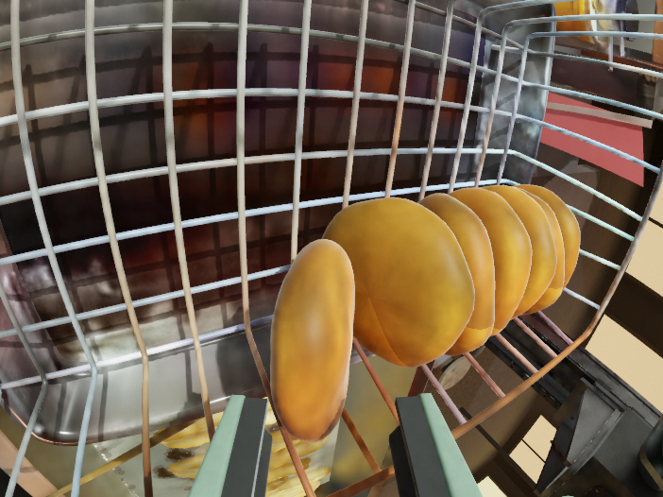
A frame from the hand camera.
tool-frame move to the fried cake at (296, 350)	Left 1.2 centimetres, up 2.2 centimetres, forward 1.0 centimetres
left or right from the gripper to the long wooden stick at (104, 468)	Left
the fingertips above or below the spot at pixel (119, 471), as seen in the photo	Above
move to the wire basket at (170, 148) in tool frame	Left 6.1 centimetres, up 8.6 centimetres, forward 4.4 centimetres
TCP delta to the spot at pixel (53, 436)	Left 16.5 centimetres, down 6.7 centimetres, forward 2.6 centimetres
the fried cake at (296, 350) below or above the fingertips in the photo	Above
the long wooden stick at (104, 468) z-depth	26.7 centimetres
